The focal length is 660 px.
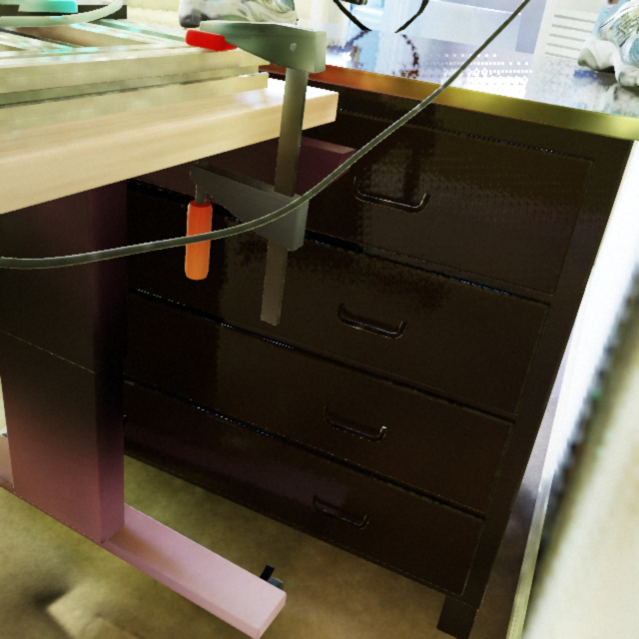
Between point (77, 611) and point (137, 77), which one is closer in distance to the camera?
point (137, 77)

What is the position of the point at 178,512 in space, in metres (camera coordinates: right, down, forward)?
(-0.247, 0.338, 1.156)

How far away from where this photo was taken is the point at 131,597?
0.997 m

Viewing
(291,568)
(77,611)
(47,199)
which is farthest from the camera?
(291,568)

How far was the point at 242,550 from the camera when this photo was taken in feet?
3.604

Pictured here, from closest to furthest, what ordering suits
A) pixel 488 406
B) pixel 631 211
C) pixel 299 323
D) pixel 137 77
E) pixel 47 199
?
pixel 47 199, pixel 137 77, pixel 488 406, pixel 299 323, pixel 631 211

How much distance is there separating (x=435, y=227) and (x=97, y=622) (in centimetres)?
73.8

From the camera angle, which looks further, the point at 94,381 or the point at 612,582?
the point at 94,381

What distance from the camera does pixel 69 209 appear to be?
751 mm

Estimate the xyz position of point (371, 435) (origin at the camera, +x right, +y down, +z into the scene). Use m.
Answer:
(0.070, 0.156, 0.888)

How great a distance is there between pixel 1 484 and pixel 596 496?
3.010 feet

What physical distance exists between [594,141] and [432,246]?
195 mm

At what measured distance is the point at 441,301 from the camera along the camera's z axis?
0.765 m

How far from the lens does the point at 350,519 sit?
0.967m

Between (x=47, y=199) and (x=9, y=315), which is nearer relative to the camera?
(x=47, y=199)

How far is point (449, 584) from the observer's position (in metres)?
0.935

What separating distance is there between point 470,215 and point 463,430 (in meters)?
0.276

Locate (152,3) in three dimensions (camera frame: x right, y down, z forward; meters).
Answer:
(-0.263, -0.496, 1.038)

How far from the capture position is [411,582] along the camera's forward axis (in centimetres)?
108.0

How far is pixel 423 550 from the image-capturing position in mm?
930

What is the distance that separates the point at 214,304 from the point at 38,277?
0.740 feet

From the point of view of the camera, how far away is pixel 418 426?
2.787 ft

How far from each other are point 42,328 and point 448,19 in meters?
2.551
